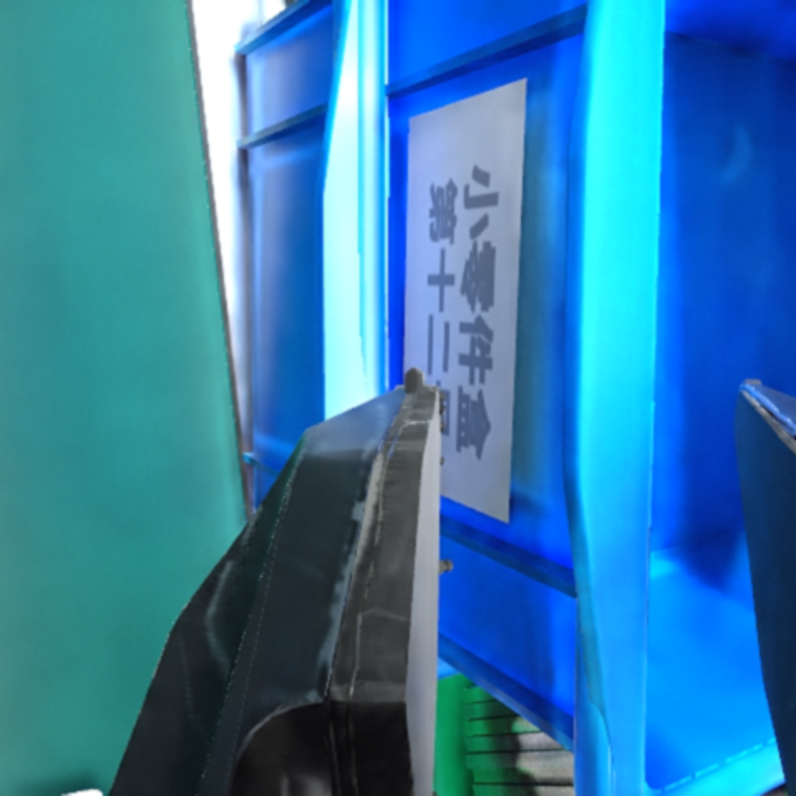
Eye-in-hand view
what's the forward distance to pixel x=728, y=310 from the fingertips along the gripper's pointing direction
Around 9.7 cm

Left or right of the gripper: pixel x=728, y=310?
Right

